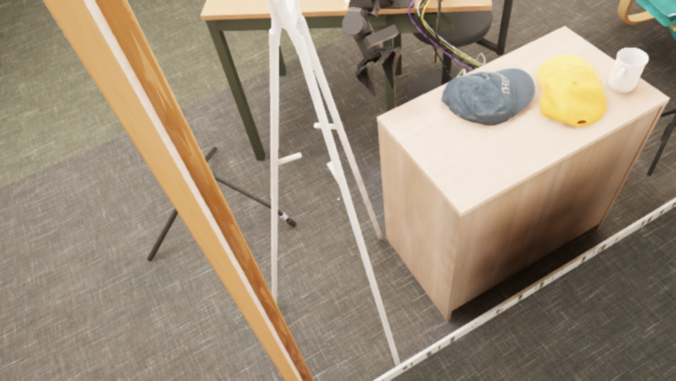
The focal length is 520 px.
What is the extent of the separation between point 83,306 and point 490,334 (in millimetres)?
1525

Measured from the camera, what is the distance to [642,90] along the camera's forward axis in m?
1.46

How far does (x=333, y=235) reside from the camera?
6.843ft

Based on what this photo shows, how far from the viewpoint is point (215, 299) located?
1.98 metres

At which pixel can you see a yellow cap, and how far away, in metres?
(569, 76), 1.403 metres

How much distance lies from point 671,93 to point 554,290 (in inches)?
45.81

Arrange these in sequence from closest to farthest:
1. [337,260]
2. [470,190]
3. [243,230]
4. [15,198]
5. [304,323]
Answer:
[470,190] → [304,323] → [337,260] → [243,230] → [15,198]

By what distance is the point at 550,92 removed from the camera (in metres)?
1.40

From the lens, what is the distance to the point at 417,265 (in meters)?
1.83

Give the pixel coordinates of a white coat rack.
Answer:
(288, 18)

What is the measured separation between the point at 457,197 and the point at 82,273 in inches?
62.40

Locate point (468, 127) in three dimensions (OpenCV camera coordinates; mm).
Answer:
(363, -175, 1453)

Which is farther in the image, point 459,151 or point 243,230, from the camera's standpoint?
point 243,230

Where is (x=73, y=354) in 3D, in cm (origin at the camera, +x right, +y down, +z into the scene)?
(-96.6, 59.6, 191.1)

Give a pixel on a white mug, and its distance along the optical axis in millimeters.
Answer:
[632, 58], 1442 millimeters

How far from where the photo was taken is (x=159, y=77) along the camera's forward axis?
567mm

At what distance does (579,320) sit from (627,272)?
266 millimetres

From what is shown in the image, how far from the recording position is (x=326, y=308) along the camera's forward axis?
1905mm

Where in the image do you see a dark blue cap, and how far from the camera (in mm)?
(489, 92), 1422 mm

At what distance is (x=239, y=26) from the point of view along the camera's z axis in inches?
70.24

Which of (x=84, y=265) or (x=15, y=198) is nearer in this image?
(x=84, y=265)
